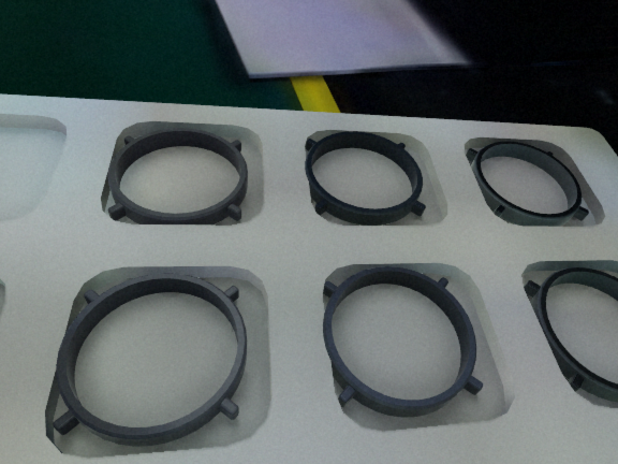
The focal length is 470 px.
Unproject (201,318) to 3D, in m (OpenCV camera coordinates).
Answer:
(-0.031, 0.025, 0.140)

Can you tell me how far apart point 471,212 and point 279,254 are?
76 millimetres

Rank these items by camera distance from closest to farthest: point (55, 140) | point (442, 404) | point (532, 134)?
1. point (442, 404)
2. point (55, 140)
3. point (532, 134)

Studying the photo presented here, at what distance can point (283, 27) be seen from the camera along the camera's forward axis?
459mm

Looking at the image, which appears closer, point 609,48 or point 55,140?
point 55,140

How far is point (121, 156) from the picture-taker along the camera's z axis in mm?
169

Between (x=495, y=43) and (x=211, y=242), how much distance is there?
1.373 ft

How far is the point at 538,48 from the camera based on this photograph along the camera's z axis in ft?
1.523

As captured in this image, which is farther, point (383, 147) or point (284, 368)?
point (383, 147)

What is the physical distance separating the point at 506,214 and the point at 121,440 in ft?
0.486

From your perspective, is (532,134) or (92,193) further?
(532,134)

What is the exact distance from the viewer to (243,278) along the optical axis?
0.490 feet

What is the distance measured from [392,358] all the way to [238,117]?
4.45 inches

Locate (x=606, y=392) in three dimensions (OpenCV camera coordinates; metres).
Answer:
(0.088, 0.048, 0.131)

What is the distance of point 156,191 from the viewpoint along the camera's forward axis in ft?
0.556

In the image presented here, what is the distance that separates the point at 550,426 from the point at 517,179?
10.9 centimetres

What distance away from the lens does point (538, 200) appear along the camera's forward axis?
0.190 m

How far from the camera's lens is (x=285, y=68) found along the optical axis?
0.413 meters

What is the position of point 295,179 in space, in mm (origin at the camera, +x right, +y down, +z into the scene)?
(-5, -19, 172)

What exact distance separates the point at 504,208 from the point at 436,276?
4.4 centimetres

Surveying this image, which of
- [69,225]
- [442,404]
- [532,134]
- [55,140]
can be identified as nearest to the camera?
[442,404]

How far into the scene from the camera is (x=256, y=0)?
487 mm

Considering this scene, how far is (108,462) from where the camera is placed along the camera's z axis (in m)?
0.108
